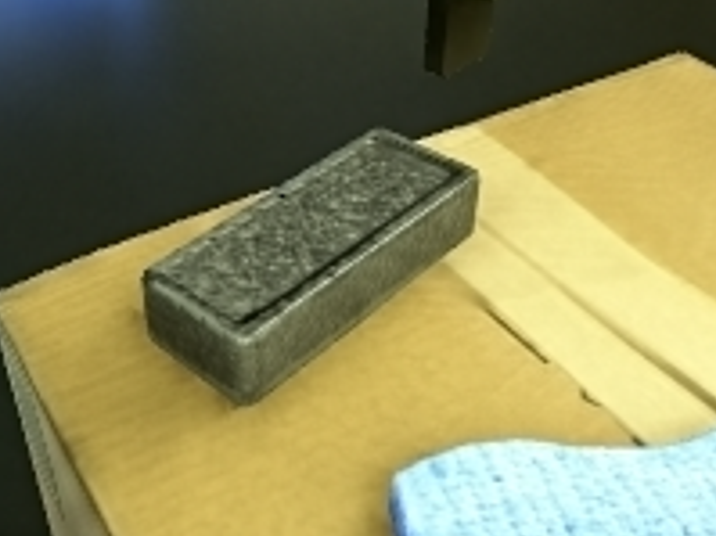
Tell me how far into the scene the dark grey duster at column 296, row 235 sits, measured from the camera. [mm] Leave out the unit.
336
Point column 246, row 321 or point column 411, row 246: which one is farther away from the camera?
point column 411, row 246
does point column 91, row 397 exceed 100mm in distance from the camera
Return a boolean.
True
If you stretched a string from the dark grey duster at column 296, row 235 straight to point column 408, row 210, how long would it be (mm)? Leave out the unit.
41
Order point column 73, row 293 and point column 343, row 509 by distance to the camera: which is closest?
point column 343, row 509
